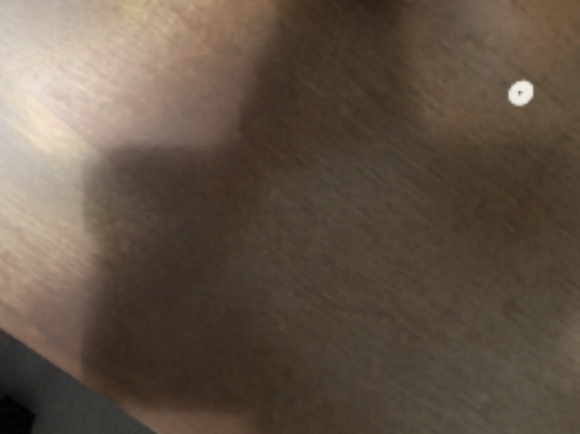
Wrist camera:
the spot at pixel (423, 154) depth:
20 cm
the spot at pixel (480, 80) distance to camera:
20 cm
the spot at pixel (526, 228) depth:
21 cm
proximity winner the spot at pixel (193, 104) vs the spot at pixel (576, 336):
The spot at pixel (193, 104)
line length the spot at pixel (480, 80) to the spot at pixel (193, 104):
7 cm
